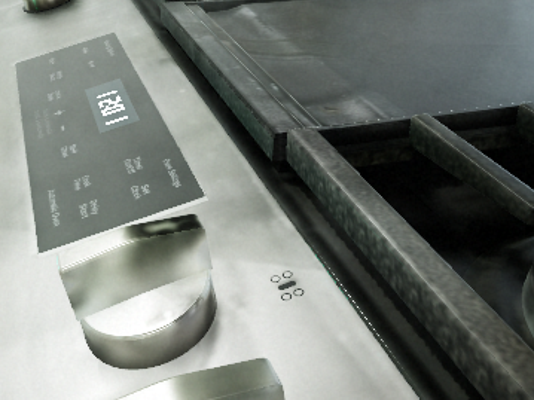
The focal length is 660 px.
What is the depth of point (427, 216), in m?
0.34
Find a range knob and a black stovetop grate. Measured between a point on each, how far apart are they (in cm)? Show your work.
Range knob: at (137, 313), depth ~ 22.4 cm
Black stovetop grate: at (388, 250), depth ~ 22.4 cm
Difference in the image plane ~ 8.8 cm
Depth difference = 22.4 - 22.4 = 0.0 cm
Straight-line distance = sqrt(difference in the image plane**2 + depth difference**2) = sqrt(8.8**2 + 0.0**2) = 8.8 cm
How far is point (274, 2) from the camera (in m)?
0.51
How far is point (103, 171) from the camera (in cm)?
33.8
